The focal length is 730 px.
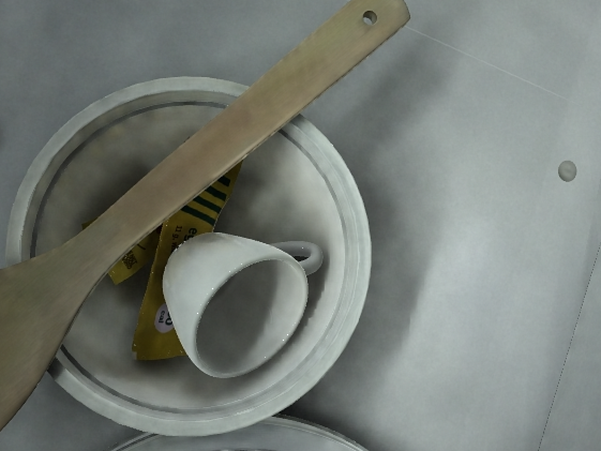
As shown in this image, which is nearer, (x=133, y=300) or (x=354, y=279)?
(x=354, y=279)

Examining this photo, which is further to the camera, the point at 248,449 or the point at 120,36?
the point at 120,36

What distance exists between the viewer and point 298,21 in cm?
39.2

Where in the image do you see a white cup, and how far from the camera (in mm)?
[224, 329], 347 mm

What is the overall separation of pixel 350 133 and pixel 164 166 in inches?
4.70

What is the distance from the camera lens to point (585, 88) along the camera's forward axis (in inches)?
16.30

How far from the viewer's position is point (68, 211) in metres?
0.34

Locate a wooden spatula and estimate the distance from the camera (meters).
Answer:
(1, 331), 0.291 meters

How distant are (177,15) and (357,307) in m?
0.18

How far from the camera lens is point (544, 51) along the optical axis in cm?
41.3

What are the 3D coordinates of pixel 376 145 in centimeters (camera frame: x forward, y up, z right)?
(39.0, 4.3, 4.1)

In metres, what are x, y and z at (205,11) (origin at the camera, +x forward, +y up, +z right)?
(0.384, 0.113, -0.050)

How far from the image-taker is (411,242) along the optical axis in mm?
386

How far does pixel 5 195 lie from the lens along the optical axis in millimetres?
356

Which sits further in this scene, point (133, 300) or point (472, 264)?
point (472, 264)

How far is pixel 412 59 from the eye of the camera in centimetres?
40.0

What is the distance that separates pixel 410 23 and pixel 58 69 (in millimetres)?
189

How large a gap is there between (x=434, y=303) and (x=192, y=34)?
190mm

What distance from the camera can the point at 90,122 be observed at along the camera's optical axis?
12.34 inches
